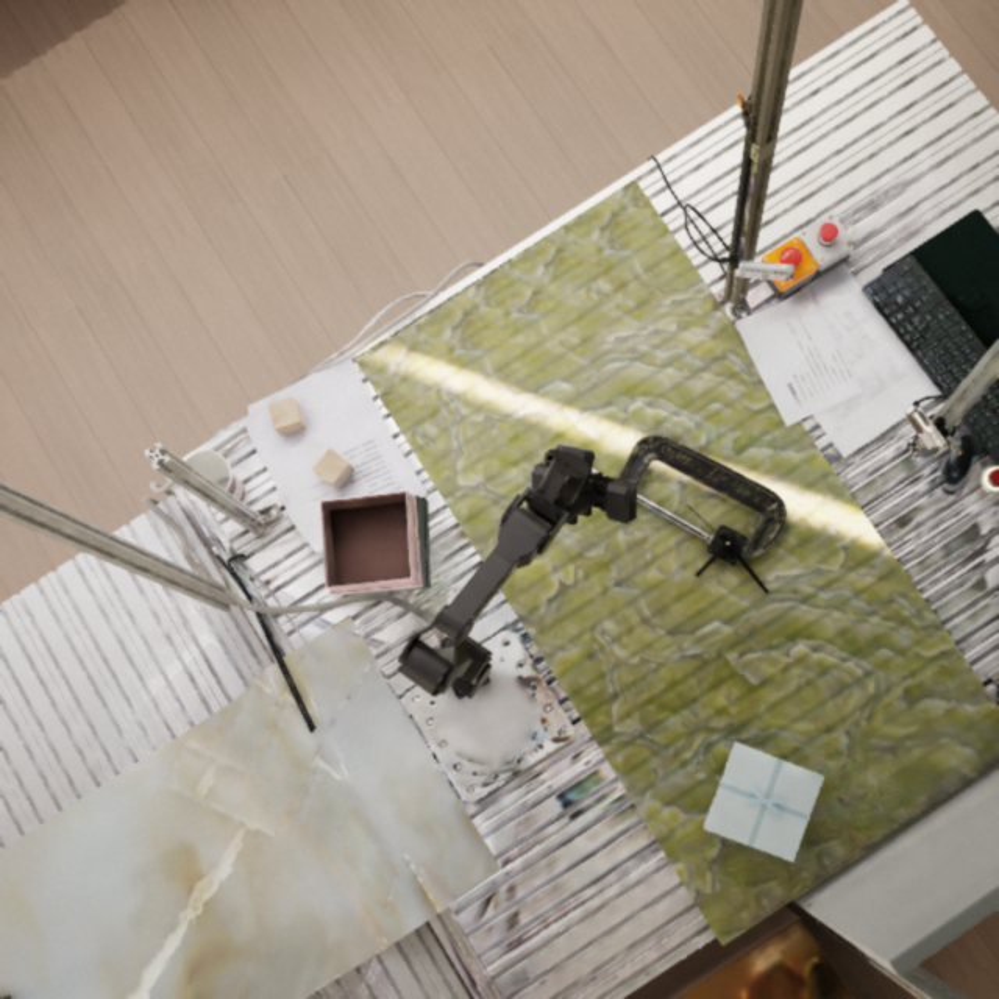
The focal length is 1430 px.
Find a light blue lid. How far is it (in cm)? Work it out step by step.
Pixel: (764, 790)
Endpoints: (718, 785), (809, 818)
Size in pixels = √((809 − 718)² + (818 − 785)²) = 97 px
Physical size ≈ 15.3 cm
Distance from the camera = focal length × physical size ÷ size in pixels = 1430 × 15.3 ÷ 97 = 225.6 cm
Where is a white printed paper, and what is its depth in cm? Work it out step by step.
Pixel: (806, 373)
Endpoints: (773, 306), (824, 408)
Size in pixels = √((824 − 773)² + (408 − 306)²) = 114 px
Physical size ≈ 20.6 cm
Distance from the camera = focal length × physical size ÷ size in pixels = 1430 × 20.6 ÷ 114 = 258.4 cm
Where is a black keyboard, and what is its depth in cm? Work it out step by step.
Pixel: (920, 320)
Endpoints: (902, 342), (951, 304)
Size in pixels = √((951 − 902)² + (342 − 304)²) = 62 px
Physical size ≈ 11.0 cm
Distance from the camera = focal length × physical size ÷ size in pixels = 1430 × 11.0 ÷ 62 = 253.7 cm
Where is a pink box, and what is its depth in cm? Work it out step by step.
Pixel: (383, 522)
Endpoints: (365, 494), (372, 588)
Size in pixels = √((372 − 365)² + (588 − 494)²) = 94 px
Physical size ≈ 15.5 cm
Distance from the camera = focal length × physical size ÷ size in pixels = 1430 × 15.5 ÷ 94 = 235.8 cm
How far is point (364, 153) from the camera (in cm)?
351.1
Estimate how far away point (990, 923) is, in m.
3.026
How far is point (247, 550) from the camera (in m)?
2.563
